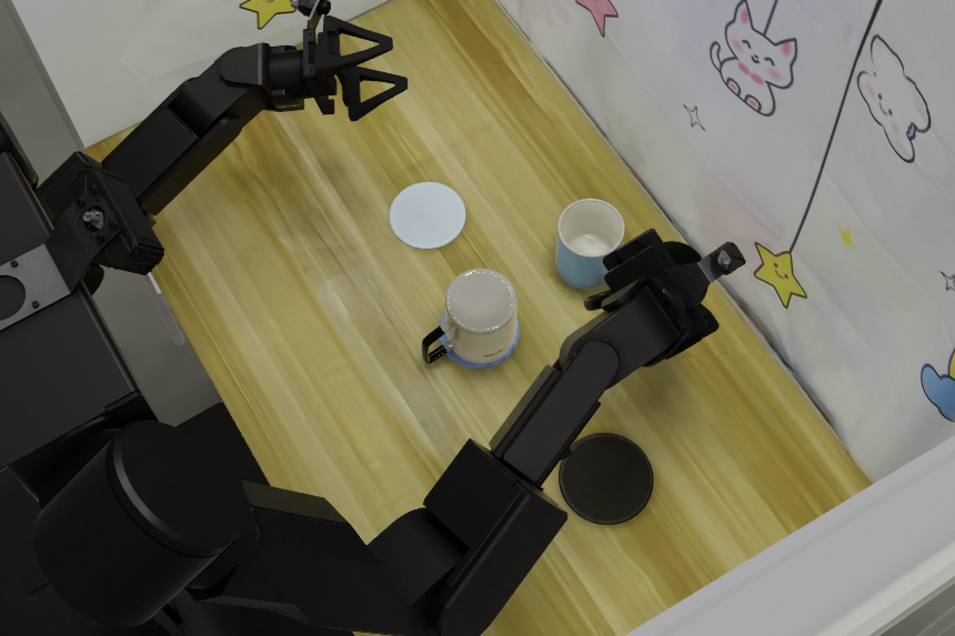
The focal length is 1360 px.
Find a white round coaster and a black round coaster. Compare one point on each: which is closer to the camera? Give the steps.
White round coaster: at (442, 207), depth: about 175.7 cm
Black round coaster: at (601, 473), depth: about 158.6 cm
Comparison: 158.6 < 175.7
Closer to the camera: black round coaster
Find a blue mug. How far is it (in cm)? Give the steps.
Position in the image: (585, 268)
Edge pixels: (580, 288), (596, 198)
Size in pixels = sqrt((596 - 580)^2 + (288 - 198)^2) = 91 px
Real size: about 11.8 cm
Depth = focal length * real size / size in pixels = 1360 * 11.8 / 91 = 176.4 cm
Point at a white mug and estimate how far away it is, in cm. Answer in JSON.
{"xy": [479, 310], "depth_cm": 158.6}
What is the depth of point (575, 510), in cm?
156.3
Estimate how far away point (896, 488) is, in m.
0.713
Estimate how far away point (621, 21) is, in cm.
163.7
